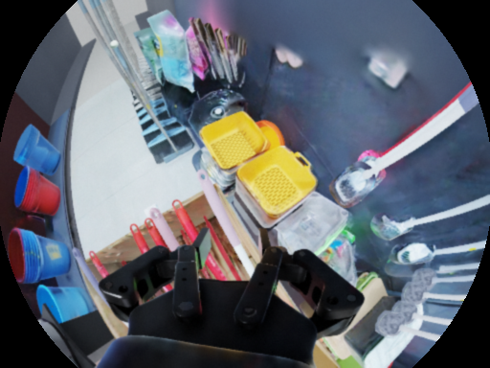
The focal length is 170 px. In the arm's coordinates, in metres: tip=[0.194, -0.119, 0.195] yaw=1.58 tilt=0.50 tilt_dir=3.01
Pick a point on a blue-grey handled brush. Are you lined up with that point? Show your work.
Blue-grey handled brush: pixel (354, 189)
Going straight down, the gripper lands at: (234, 238)
Offset right in the picture ≈ 0.266 m
Offset up in the picture ≈ 0.095 m
Picture right, in the arm's axes = (cos(yaw), sin(yaw)) = (cos(1.58), sin(1.58)) = (-0.009, 1.000)
Picture up, in the arm's axes = (-sin(yaw), cos(yaw)) = (-1.000, -0.009)
Move = offset right × picture right + offset up × picture up = 0.266 × (-0.009, 1.000) + 0.095 × (-1.000, -0.009) = (-0.097, 0.265) m
Goal = tip + move = (0.194, -0.119) + (-0.097, 0.265) = (0.097, 0.146) m
Length of the move = √((-0.097)² + 0.265²) = 0.282 m
Lined up (within 0.02 m)? 0.282 ≥ 0.02, so no
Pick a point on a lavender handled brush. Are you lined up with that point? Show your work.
Lavender handled brush: pixel (77, 256)
Going straight down, the gripper lands at: (234, 238)
Offset right in the picture ≈ -0.355 m
Offset up in the picture ≈ -0.085 m
Picture right, in the arm's axes = (cos(yaw), sin(yaw)) = (cos(1.58), sin(1.58)) = (-0.009, 1.000)
Picture up, in the arm's axes = (-sin(yaw), cos(yaw)) = (-1.000, -0.009)
Move = offset right × picture right + offset up × picture up = -0.355 × (-0.009, 1.000) + (-0.085) × (-1.000, -0.009) = (0.088, -0.354) m
Goal = tip + move = (0.194, -0.119) + (0.088, -0.354) = (0.282, -0.473) m
Length of the move = √(0.088² + (-0.354)²) = 0.365 m
Lined up (within 0.02 m)? 0.365 ≥ 0.02, so no
